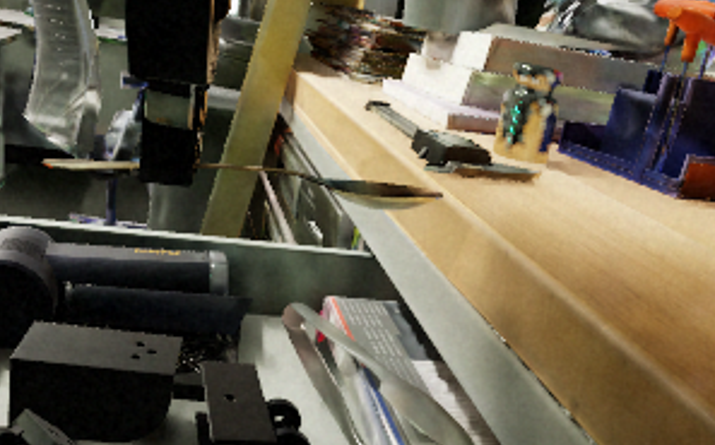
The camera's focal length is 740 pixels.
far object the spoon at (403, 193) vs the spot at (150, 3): the spoon at (403, 193)
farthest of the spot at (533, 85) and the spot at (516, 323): the spot at (533, 85)
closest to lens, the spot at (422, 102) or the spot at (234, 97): the spot at (422, 102)
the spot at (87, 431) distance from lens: 37.1 cm
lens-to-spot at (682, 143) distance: 51.5 cm
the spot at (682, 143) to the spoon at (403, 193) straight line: 27.5 cm
